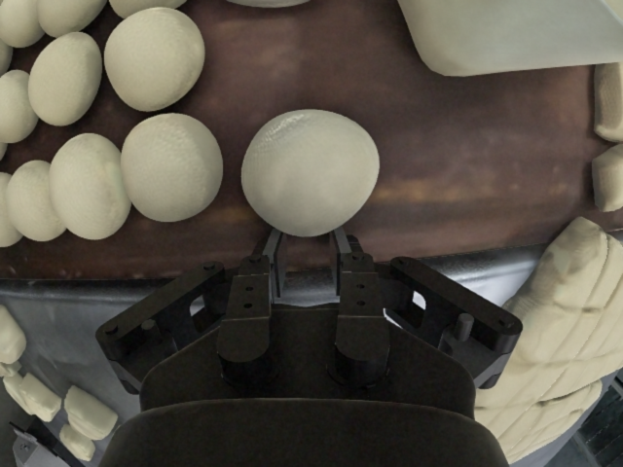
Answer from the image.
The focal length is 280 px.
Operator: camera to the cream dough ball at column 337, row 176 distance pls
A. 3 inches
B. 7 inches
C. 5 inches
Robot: C
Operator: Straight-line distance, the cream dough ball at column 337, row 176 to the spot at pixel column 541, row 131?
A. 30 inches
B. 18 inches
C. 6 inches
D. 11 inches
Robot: C
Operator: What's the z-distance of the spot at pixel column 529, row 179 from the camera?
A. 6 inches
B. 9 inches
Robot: A
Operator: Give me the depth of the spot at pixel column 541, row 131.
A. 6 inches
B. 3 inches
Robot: A
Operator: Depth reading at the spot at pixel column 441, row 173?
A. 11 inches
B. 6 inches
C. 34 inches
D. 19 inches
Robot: B
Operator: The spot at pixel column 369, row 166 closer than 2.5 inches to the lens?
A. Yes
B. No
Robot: B
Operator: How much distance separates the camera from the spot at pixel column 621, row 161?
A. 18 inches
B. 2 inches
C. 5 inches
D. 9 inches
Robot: C
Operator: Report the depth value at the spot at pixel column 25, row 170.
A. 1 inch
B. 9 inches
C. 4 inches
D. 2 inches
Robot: C
